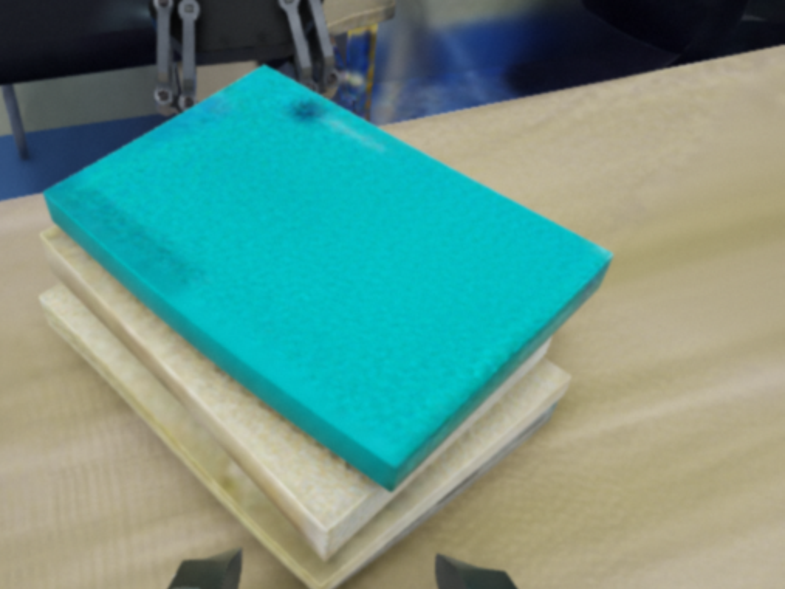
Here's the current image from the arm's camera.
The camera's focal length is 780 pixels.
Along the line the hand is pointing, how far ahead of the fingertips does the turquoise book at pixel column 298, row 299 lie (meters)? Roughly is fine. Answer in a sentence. The turquoise book at pixel column 298, row 299 lies ahead of the gripper tips, along the gripper axis, by 0.06 m.
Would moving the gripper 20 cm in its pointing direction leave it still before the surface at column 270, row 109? No
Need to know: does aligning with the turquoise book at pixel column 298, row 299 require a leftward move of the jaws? Yes
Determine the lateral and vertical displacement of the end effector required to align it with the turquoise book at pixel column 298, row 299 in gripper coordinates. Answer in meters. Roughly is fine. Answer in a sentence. The alignment correction needed for the turquoise book at pixel column 298, row 299 in the gripper frame is 0.01 m to the left and 0.08 m up.
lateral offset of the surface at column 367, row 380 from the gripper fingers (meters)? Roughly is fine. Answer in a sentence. Lining my fingers up with the surface at column 367, row 380 takes a sideways move of 0.01 m to the right.
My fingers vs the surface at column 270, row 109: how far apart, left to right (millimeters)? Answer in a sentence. To be in line with the surface at column 270, row 109, the fingertips should slide 28 mm to the left.
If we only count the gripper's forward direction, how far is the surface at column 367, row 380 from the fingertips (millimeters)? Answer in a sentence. In the gripper's forward direction, the gap from the tips to the surface at column 367, row 380 measures 37 mm.
